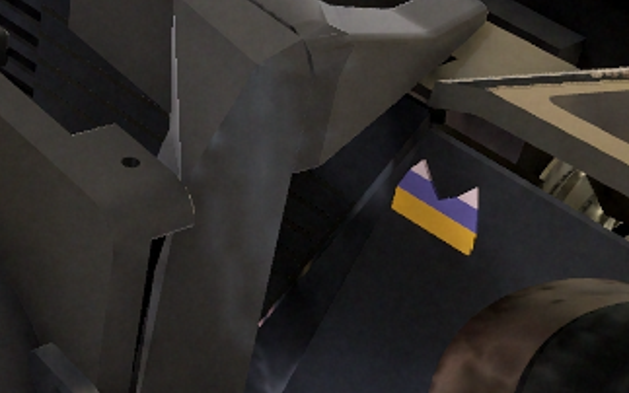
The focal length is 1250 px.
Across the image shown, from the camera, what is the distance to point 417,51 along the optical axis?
0.196 meters

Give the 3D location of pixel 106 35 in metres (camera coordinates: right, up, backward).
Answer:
(-0.030, 0.023, -0.185)

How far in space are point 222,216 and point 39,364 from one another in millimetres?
32

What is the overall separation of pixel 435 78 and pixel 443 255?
29 millimetres

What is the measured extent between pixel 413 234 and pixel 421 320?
1.6cm

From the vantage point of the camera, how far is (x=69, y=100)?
261 mm

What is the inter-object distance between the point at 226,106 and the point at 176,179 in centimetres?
1.3

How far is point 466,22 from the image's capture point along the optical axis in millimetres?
220

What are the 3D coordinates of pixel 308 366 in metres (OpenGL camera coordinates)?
(-0.001, -0.033, -0.239)

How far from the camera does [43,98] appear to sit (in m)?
0.266

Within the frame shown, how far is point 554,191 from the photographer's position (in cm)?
26.3

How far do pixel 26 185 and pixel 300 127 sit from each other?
3.7 cm

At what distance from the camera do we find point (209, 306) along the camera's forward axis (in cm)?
17.8

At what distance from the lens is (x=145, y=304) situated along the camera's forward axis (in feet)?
0.566

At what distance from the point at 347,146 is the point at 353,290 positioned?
0.086ft

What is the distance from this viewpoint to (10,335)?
0.174 m

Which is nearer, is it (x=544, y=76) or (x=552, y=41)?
(x=544, y=76)

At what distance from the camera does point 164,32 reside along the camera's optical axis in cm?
17.4

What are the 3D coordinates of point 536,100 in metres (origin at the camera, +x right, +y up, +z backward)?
(0.035, 0.015, -0.194)
